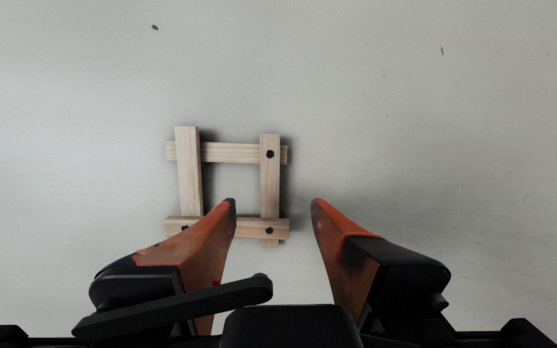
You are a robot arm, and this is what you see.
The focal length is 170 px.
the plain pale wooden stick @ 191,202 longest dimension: 8 cm
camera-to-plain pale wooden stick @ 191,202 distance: 15 cm
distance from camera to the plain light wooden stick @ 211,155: 15 cm
